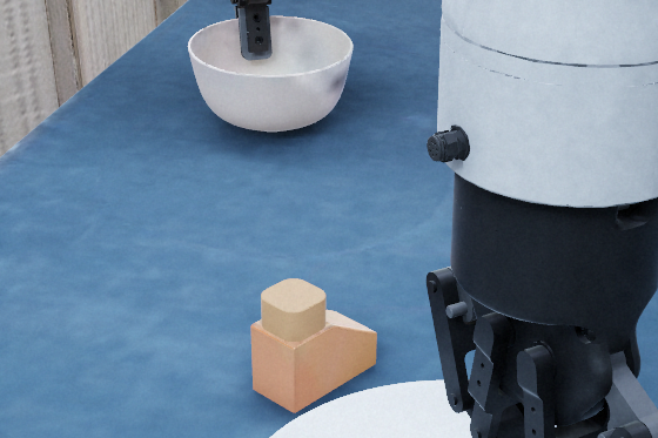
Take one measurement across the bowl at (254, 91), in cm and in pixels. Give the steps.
Physical span ≈ 10.5 cm
Edges: (194, 73), (347, 73)
Span in pixels = 347 - 194 = 153 px
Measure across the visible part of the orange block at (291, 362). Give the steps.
Physical span ≈ 5.9 cm
Edges: (264, 396), (332, 311)
Span in pixels = √((332 - 264)² + (396 - 311)²) = 109 px
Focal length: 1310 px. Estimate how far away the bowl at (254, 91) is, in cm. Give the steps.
Distance = focal length × physical span / span in pixels = 1310 × 10.5 / 153 = 89.9 cm
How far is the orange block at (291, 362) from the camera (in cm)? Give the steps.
Distance = focal length × physical span / span in pixels = 1310 × 5.9 / 109 = 70.9 cm
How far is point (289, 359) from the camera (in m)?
0.643
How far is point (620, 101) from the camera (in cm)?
38.6
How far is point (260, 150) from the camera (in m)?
0.907
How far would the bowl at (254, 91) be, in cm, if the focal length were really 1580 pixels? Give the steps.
Distance = focal length × physical span / span in pixels = 1580 × 10.5 / 153 = 108.4 cm
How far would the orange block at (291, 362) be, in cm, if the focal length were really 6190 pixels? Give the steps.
Distance = focal length × physical span / span in pixels = 6190 × 5.9 / 109 = 335.1 cm
